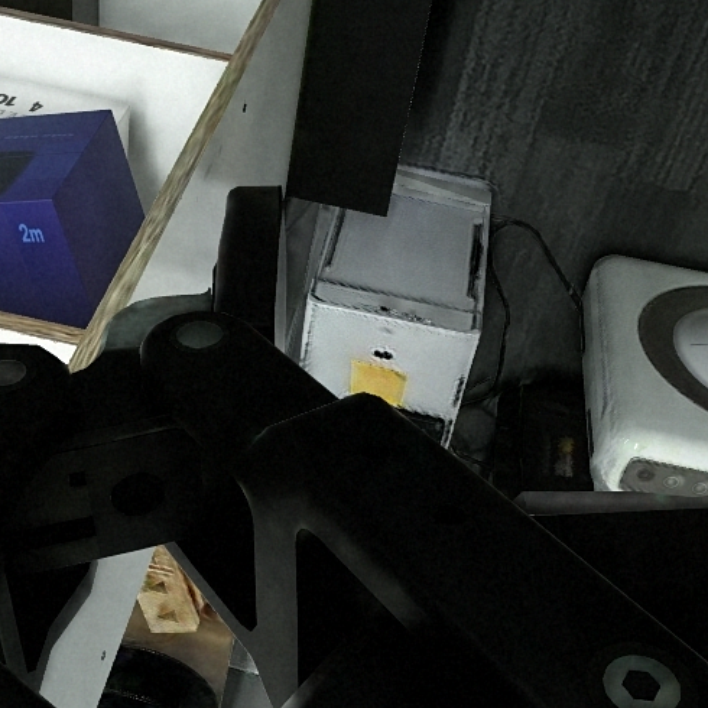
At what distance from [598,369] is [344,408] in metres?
1.430

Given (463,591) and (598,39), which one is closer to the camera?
(463,591)

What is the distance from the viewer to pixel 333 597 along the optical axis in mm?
96

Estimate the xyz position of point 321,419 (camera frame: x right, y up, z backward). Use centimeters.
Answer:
(-0.3, -0.5, -9.0)

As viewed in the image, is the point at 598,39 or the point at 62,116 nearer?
the point at 62,116

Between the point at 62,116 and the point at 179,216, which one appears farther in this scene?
the point at 62,116

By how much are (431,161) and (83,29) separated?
0.971 meters

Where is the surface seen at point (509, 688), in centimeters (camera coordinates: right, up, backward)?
(1.0, -2.1, -6.9)

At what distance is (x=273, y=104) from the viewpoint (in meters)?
0.909

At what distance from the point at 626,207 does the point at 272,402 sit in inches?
64.10

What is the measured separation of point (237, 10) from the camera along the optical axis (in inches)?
40.27

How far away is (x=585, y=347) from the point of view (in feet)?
5.240

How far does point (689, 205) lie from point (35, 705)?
167.1cm

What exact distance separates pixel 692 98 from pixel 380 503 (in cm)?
157.2

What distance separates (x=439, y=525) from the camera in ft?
0.259

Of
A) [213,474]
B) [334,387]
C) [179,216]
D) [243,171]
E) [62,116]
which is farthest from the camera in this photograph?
[334,387]

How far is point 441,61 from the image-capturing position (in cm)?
155.6

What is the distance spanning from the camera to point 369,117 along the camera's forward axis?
1088 millimetres

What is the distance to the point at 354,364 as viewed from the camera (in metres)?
1.434

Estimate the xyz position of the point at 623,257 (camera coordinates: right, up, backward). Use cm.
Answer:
(40.2, 14.3, -167.0)

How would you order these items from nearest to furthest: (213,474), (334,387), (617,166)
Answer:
(213,474) → (334,387) → (617,166)

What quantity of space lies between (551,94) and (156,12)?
2.305 ft

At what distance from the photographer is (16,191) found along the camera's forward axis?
61.7 cm
